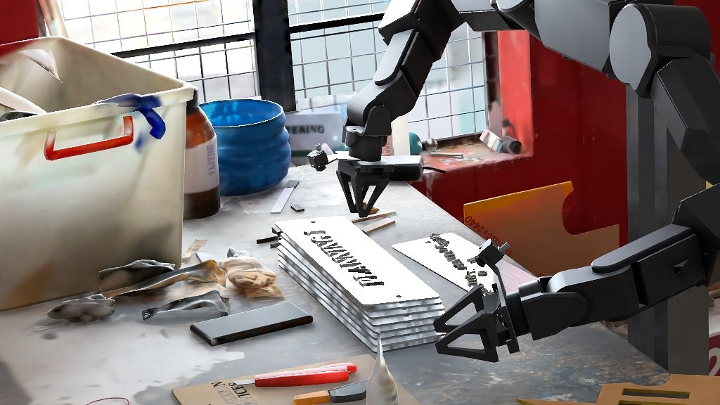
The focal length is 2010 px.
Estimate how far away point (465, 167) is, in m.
3.935
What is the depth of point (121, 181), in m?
3.150
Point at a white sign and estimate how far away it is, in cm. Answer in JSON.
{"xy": [378, 267], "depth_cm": 302.6}
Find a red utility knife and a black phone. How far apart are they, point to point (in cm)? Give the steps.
Red utility knife: at (334, 373), depth ≈ 277.2 cm
Black phone: at (247, 322), depth ≈ 299.7 cm
Difference across the image ≈ 14.4 cm
Depth difference = 299.7 - 277.2 = 22.5 cm
Distance = √(difference across the image² + depth difference²) = √(14.4² + 22.5²) = 26.7 cm
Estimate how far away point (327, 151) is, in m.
3.867
